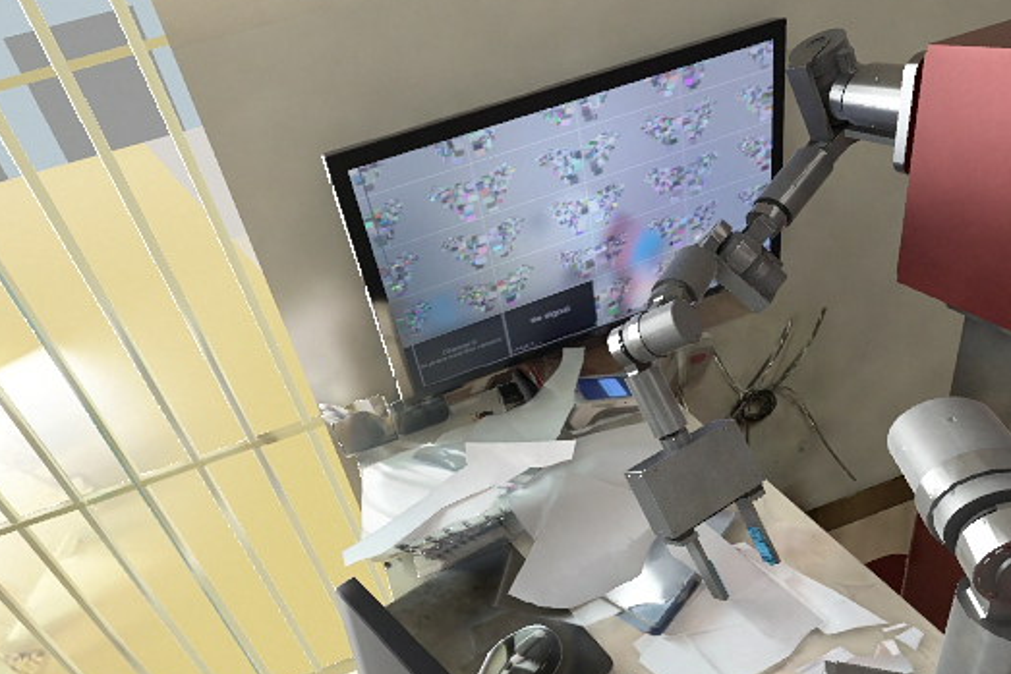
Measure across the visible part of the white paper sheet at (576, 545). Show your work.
Physical size ≈ 14.0 cm
Edges: (539, 528), (639, 575)
Size in pixels = √((639 − 539)² + (575 − 528)²) = 110 px
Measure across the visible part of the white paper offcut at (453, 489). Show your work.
Physical size ≈ 33.9 cm
Edges: (342, 558), (532, 442)
Size in pixels = √((532 − 342)² + (558 − 442)²) = 223 px
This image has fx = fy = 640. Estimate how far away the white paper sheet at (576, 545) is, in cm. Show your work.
Depth = focal length × physical size ÷ size in pixels = 640 × 14.0 ÷ 110 = 81.5 cm
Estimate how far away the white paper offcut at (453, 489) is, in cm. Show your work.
Depth = focal length × physical size ÷ size in pixels = 640 × 33.9 ÷ 223 = 97.3 cm
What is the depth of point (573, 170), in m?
1.06
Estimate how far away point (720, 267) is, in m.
0.88
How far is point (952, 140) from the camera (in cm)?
69.8
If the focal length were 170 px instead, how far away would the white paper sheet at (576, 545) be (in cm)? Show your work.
Depth = focal length × physical size ÷ size in pixels = 170 × 14.0 ÷ 110 = 21.6 cm
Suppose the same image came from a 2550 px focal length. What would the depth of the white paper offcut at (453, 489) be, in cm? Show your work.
Depth = focal length × physical size ÷ size in pixels = 2550 × 33.9 ÷ 223 = 387.6 cm
